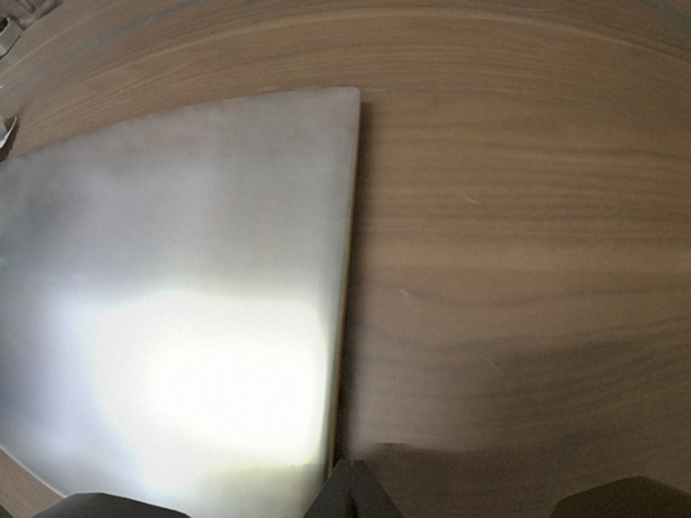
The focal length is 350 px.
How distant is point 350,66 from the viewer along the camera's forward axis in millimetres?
187

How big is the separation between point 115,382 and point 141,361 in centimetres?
2.0

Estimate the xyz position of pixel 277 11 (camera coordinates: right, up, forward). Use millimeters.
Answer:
(-52, 190, 220)

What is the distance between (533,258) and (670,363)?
9.1 centimetres

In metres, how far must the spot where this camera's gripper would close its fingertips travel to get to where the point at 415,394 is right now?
0.039

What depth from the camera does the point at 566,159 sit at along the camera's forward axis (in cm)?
14.9

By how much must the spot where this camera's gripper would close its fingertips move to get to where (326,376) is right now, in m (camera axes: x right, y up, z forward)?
(-0.009, 0.032, 0.012)

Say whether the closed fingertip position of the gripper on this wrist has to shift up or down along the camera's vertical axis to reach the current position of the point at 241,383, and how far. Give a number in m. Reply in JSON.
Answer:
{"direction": "up", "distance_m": 0.027}

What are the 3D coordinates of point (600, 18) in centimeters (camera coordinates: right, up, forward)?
(20.0, 18.8, 17.9)

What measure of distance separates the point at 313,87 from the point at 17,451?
0.294m

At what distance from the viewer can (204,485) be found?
113 mm

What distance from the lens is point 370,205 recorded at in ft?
0.515

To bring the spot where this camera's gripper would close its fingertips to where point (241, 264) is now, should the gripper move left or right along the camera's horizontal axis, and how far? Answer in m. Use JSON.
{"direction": "left", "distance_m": 0.044}

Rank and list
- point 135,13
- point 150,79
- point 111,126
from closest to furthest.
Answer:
point 111,126
point 150,79
point 135,13

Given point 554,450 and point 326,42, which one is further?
point 326,42

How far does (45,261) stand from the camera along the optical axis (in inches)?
6.39

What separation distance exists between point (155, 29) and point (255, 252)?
11.09 inches

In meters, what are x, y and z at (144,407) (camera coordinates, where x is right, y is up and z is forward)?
(-0.087, -0.064, 0.126)

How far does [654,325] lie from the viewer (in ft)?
0.385

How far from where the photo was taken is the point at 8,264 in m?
0.171

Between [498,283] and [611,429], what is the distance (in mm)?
86

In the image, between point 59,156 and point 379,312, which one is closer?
point 379,312

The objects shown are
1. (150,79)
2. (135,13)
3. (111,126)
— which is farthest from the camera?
(135,13)

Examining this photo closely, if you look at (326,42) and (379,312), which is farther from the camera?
(326,42)

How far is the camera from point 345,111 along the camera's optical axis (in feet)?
0.510

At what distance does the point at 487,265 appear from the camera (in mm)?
140

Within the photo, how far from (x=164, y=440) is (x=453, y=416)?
0.119m
